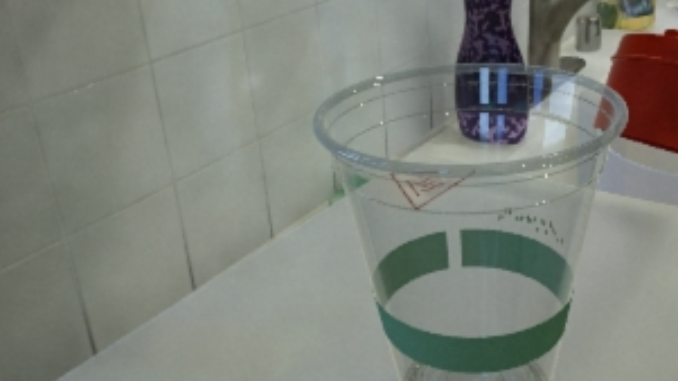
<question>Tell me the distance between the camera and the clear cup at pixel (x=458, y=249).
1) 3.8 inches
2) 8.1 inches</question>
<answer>2</answer>
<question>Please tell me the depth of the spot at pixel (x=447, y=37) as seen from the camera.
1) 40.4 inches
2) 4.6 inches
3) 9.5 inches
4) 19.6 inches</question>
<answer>1</answer>
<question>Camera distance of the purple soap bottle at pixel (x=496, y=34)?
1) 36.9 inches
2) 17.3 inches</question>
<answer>1</answer>
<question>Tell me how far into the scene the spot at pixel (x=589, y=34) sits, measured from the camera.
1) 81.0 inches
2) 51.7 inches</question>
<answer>2</answer>
